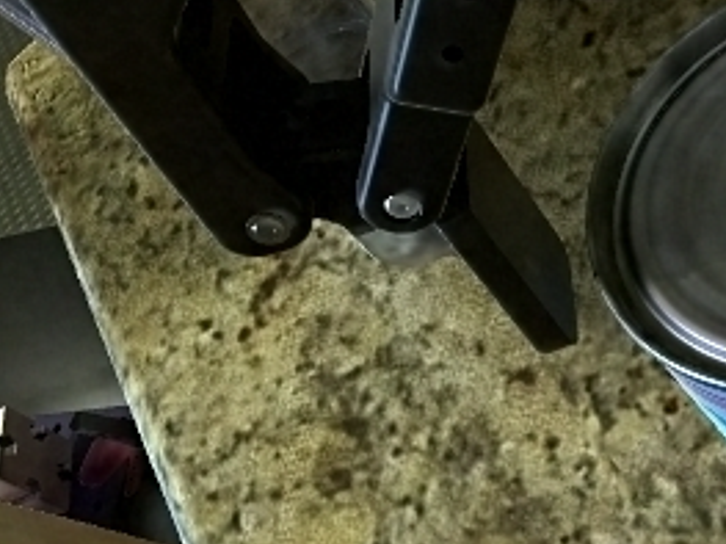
Is pixel 650,1 more than 180 millimeters from where the picture was taken? True or false?
Answer: true
i need the depth for pixel 429,387
Use millimeters.
Answer: That's 350 millimeters.
Is pixel 683,153 in excess of 100 millimeters from the lens? True or false?
Answer: true
